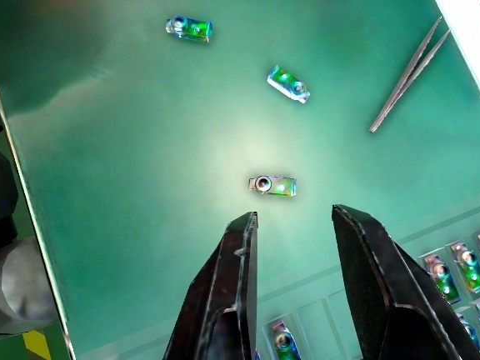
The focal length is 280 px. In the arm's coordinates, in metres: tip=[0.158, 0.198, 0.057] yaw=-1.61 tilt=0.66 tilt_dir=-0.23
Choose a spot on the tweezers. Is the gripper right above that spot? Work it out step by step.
Tweezers: pixel (398, 91)
Going straight down, the gripper lands at: (265, 217)
Offset right in the picture ~ 0.103 m
Offset up in the picture ~ 0.094 m
Picture right, in the arm's axes = (cos(yaw), sin(yaw)) = (cos(-1.61), sin(-1.61)) = (-0.039, -0.999)
Picture up, in the arm's axes = (-sin(yaw), cos(yaw)) = (0.999, -0.039)
Move = offset right * picture right + offset up * picture up = 0.103 * (-0.039, -0.999) + 0.094 * (0.999, -0.039) = (0.090, -0.107) m
Target = tip + move = (0.158, 0.198) + (0.090, -0.107) = (0.248, 0.091) m
Distance to move = sqrt(0.090**2 + (-0.107)**2) = 0.140 m
Lined up (within 0.02 m)? 0.140 >= 0.02, so no
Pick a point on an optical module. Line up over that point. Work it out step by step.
Optical module: pixel (183, 25)
Going straight down, the gripper lands at: (265, 217)
Offset right in the picture ~ -0.059 m
Offset up in the picture ~ 0.140 m
Picture right, in the arm's axes = (cos(yaw), sin(yaw)) = (cos(-1.61), sin(-1.61)) = (-0.039, -0.999)
Picture up, in the arm's axes = (-sin(yaw), cos(yaw)) = (0.999, -0.039)
Move = offset right * picture right + offset up * picture up = -0.059 * (-0.039, -0.999) + 0.140 * (0.999, -0.039) = (0.142, 0.053) m
Target = tip + move = (0.158, 0.198) + (0.142, 0.053) = (0.300, 0.251) m
Distance to move = sqrt(0.142**2 + 0.053**2) = 0.152 m
Lined up to begin with (within 0.02 m)? 0.152 >= 0.02, so no
